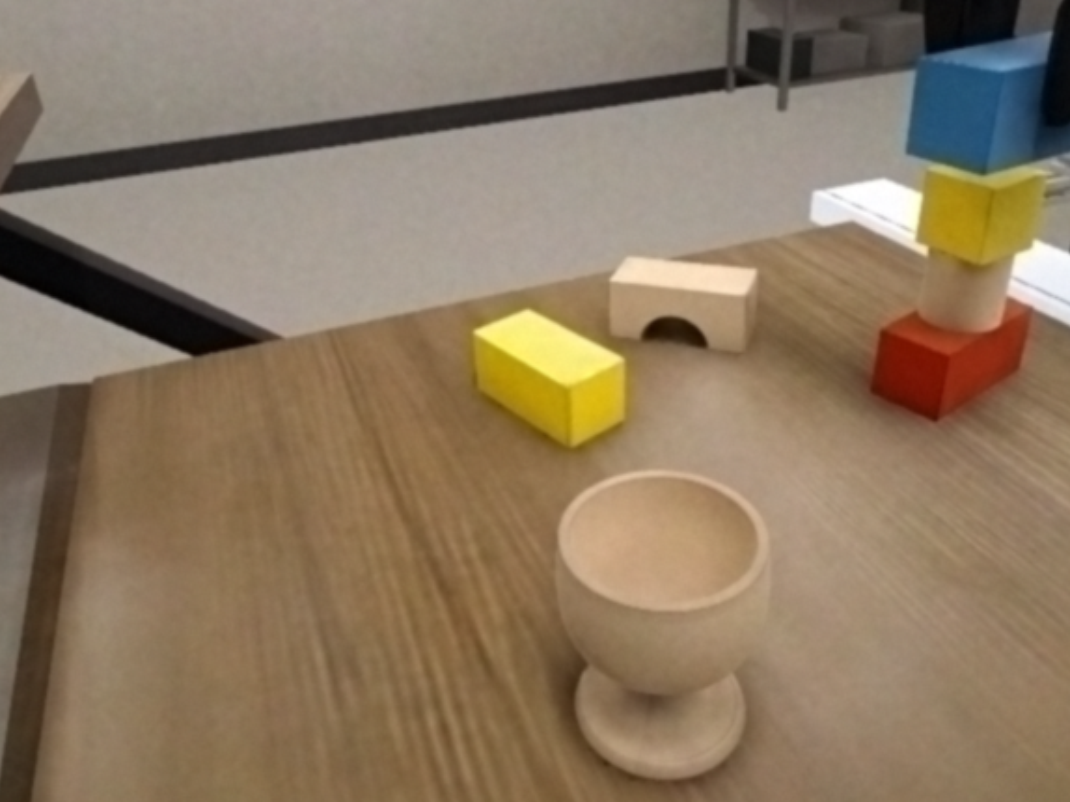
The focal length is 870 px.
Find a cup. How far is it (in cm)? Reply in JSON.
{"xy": [662, 638], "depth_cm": 18.1}
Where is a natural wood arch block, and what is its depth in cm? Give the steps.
Position in the image: (685, 293)
Endpoints: (609, 297), (754, 312)
Apparent size = √((754 − 609)² + (312 − 297)²) = 146 px
Real size ≈ 6.4 cm
Distance = focal length × real size / apparent size = 870 × 6.4 / 146 = 38.1 cm
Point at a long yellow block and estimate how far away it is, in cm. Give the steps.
Position in the image: (565, 366)
Endpoints: (473, 339), (624, 417)
Apparent size = √((624 − 473)² + (417 − 339)²) = 170 px
Real size ≈ 6.9 cm
Distance = focal length × real size / apparent size = 870 × 6.9 / 170 = 35.3 cm
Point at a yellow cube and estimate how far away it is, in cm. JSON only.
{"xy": [946, 222], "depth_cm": 31.9}
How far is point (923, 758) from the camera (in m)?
0.209
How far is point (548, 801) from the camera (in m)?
0.204
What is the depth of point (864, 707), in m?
0.222
